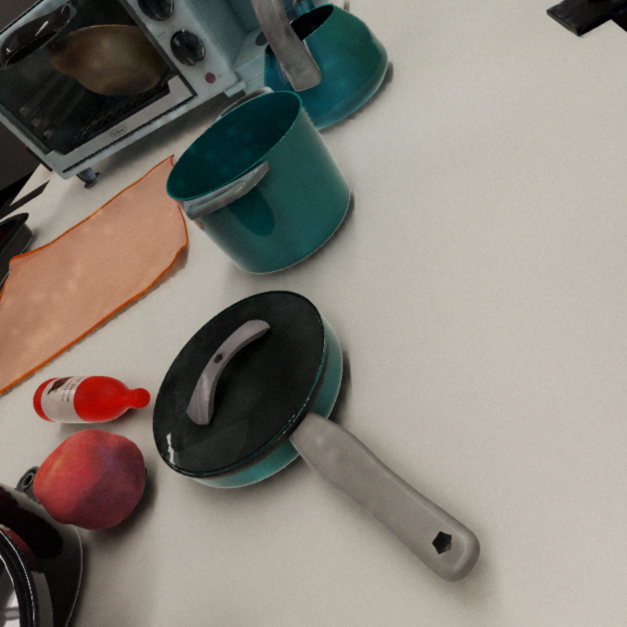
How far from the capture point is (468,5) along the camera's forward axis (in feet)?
1.597

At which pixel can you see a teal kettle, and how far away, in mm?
(332,56), 436 mm

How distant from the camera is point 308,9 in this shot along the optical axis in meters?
0.502

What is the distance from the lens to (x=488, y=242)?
0.281 m

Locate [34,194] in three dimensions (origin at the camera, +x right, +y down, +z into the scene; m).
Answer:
(-0.499, -0.215, 0.926)

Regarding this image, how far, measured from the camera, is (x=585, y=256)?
0.242 metres

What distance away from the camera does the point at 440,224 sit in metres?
0.311

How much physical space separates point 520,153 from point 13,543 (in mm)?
334

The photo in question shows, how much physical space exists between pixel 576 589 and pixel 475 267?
159mm

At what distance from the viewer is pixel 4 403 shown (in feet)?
1.538

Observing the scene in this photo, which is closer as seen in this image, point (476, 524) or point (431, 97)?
point (476, 524)

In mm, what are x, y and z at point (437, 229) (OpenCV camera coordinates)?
(77, -52, 310)

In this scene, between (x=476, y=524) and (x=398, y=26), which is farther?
(x=398, y=26)

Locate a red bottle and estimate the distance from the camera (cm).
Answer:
(53, 404), 36.0 cm

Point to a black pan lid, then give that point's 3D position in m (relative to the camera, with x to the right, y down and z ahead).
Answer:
[224,404], at (-0.045, 0.046, 0.263)

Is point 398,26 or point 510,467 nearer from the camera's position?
point 510,467

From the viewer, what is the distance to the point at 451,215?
0.311 m

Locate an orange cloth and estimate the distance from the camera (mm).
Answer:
(40, 310), 558 mm

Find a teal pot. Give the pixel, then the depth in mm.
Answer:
(233,173), 413 mm

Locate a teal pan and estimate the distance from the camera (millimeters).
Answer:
[368, 491], 196 millimeters

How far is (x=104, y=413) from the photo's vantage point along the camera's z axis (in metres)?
0.342

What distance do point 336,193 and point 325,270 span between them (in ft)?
0.186

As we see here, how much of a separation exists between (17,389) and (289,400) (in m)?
0.346
